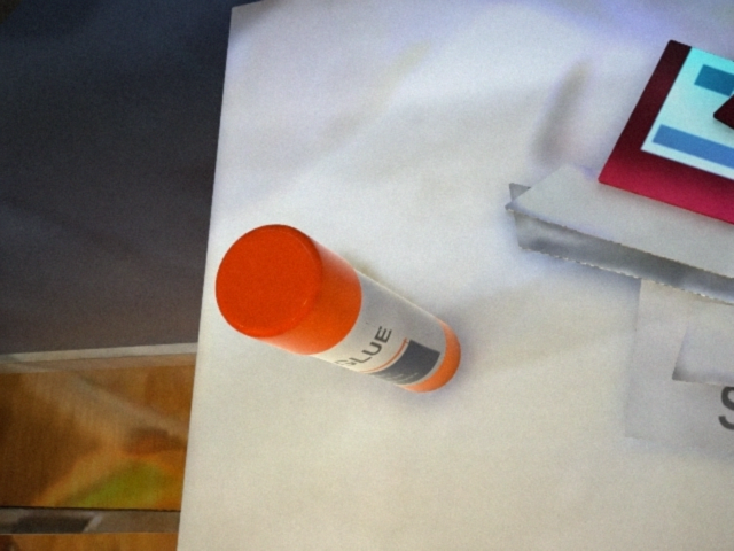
Which of the point at column 454, row 240 and the point at column 115, row 338 is at the greater distance from the camera? Answer in a sentence.
Answer: The farther one is the point at column 115, row 338.
Tell me how much more distant the point at column 55, row 394 is than the point at column 602, row 336. Answer in a sentence.
Answer: It's 103.1 cm farther away.
please estimate depth for the point at column 570, row 148
Tell me briefly.
Answer: Roughly 28.6 cm from the viewpoint.
So how far away from us is the point at column 634, row 284 in this picture? Tell me briefly.
Answer: Somewhere near 26.5 cm.
